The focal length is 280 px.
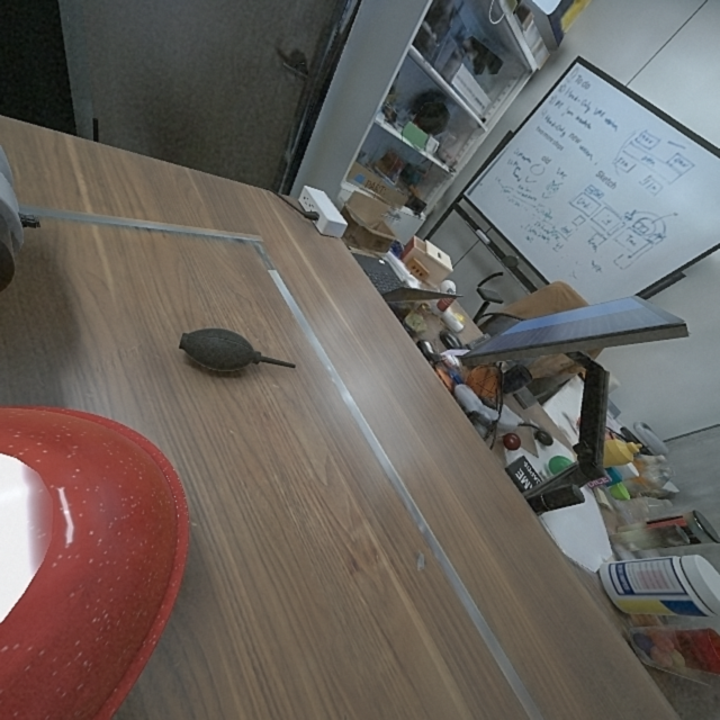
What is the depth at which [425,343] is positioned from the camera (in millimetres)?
919

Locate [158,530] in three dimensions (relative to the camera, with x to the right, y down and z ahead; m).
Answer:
(-0.095, 0.080, 0.130)

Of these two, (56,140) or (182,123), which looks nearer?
(56,140)

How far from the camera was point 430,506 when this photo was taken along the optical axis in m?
0.42

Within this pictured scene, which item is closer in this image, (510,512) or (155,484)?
(155,484)

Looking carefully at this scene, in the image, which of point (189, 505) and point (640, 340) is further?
point (640, 340)

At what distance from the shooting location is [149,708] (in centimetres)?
19.6

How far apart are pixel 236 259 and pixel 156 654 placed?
20.00 inches

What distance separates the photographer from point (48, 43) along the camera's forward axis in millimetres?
1013

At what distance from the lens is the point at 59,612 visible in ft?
0.29

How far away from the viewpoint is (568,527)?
30.83 inches

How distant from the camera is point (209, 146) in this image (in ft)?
4.92

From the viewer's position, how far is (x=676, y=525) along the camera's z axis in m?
0.76

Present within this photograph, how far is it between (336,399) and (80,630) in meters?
0.35

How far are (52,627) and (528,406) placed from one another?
1.21m

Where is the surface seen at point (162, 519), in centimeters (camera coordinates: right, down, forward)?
(-9.7, 7.8, 13.6)

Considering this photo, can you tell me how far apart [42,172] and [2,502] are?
1.810 feet
